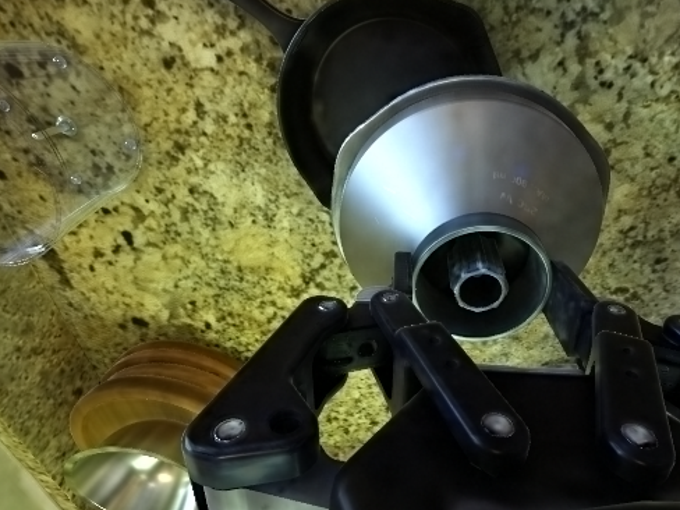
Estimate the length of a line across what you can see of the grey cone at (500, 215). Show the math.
Actual size ≈ 12.6 cm
Edges: (350, 134), (587, 262)
Size in pixels = √((587 − 350)² + (262 − 134)²) = 269 px
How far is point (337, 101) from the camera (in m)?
0.301
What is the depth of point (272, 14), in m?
0.250
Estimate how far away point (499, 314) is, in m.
0.181
